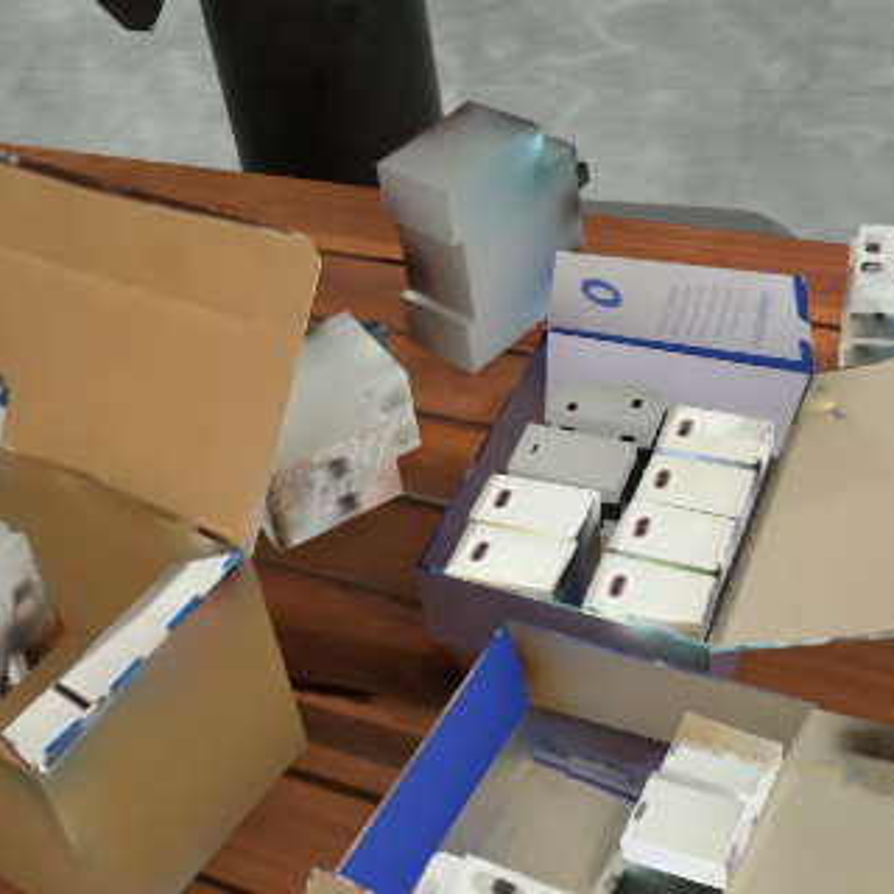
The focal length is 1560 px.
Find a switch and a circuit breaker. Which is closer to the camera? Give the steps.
Switch: at (680, 543), depth ~ 50.8 cm
Circuit breaker: at (479, 244), depth ~ 62.4 cm
Depths: 50.8 < 62.4
Closer: switch
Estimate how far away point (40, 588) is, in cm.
57.1
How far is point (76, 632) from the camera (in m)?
0.590
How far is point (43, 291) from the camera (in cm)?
52.8
